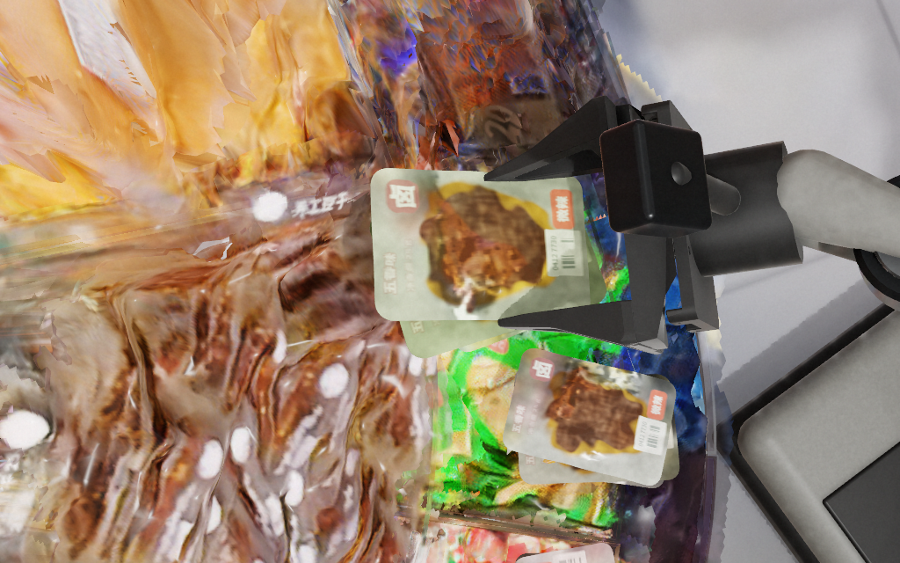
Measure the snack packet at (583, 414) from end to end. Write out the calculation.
True span ≈ 11.2 cm
Edges: (511, 397), (668, 435)
Apparent span = √((668 - 511)² + (435 - 397)²) = 162 px
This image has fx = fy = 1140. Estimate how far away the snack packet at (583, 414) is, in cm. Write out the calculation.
Depth = focal length · true span / apparent span = 1140 · 11.2 / 162 = 78.8 cm
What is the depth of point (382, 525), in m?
0.580
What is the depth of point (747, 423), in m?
1.588
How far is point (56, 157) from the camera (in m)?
0.534
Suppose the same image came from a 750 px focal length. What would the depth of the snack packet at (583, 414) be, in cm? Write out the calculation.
Depth = focal length · true span / apparent span = 750 · 11.2 / 162 = 51.9 cm
